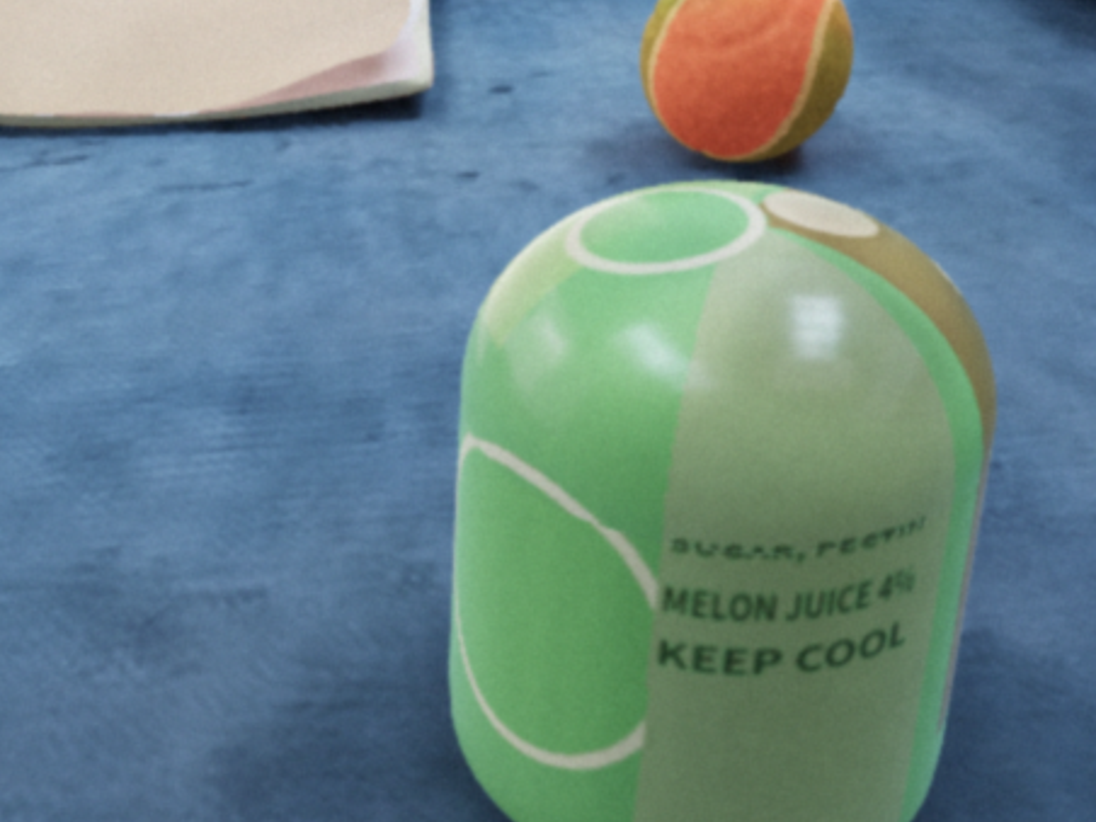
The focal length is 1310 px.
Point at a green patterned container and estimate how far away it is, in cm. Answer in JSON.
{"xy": [706, 689], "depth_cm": 11.7}
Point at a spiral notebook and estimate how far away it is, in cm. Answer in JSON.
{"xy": [88, 10], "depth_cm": 37.5}
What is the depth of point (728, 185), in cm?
13.1
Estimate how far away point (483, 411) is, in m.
0.123
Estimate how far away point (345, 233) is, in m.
0.274
